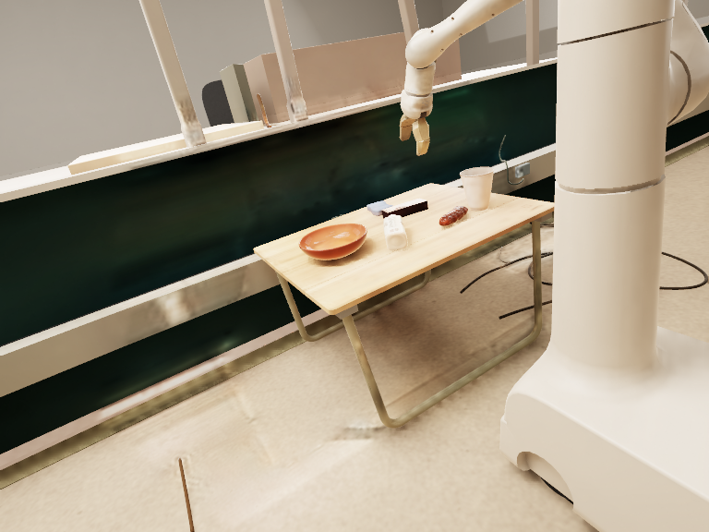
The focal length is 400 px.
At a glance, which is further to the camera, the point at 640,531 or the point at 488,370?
the point at 488,370

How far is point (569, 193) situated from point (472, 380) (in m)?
0.744

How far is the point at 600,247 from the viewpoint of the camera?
25.46 inches

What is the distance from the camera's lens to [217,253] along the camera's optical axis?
147.6cm

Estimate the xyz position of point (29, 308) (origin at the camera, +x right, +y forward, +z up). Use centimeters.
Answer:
(-100.0, 122.9, -12.9)

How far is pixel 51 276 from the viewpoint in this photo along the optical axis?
1237 mm

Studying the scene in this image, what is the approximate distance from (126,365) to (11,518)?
1.595 feet

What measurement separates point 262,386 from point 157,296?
469mm

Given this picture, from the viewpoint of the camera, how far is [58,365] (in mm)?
1188

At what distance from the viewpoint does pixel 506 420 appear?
0.875 metres

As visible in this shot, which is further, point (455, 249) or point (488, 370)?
point (488, 370)

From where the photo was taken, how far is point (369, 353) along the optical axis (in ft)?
4.821

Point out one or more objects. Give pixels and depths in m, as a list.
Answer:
- white bottle (396,231): 1.118 m
- whitish cup (476,198): 1.265 m

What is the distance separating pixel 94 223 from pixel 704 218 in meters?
2.586

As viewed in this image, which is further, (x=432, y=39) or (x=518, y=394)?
(x=432, y=39)

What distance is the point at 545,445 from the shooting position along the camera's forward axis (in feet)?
2.609

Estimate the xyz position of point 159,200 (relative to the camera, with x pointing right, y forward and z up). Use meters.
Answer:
(-0.650, 1.331, 0.217)

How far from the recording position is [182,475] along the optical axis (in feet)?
3.667
